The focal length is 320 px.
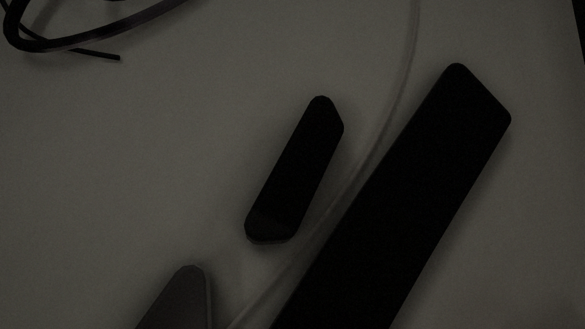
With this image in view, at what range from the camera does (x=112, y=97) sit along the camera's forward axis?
153 millimetres

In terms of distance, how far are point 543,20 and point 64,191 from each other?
0.919ft

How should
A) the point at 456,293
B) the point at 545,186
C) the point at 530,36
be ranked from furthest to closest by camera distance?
the point at 530,36, the point at 545,186, the point at 456,293

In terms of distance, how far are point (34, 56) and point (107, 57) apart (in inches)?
1.33

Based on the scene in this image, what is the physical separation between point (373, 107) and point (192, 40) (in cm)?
10.1

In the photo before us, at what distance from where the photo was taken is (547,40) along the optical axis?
19.6cm

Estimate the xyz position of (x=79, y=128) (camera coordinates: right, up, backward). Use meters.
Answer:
(-0.096, 0.016, -0.146)

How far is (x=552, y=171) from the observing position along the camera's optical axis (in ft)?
0.544

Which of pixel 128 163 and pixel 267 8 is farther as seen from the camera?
pixel 267 8

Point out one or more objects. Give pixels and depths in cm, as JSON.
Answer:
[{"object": "small black block", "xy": [304, 169], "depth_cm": 12.9}, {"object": "long black bar", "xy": [370, 233], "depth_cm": 13.2}]

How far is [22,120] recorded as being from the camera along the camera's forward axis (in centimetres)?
14.5

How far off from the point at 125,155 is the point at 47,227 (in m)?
0.041

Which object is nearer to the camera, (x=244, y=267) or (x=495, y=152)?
(x=244, y=267)

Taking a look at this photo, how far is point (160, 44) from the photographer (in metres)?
0.166

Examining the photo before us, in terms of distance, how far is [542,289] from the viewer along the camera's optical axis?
0.475ft

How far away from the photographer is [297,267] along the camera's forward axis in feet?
0.448

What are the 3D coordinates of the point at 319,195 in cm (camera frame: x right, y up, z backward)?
(1.2, -1.4, -14.8)

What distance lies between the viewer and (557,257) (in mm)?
151
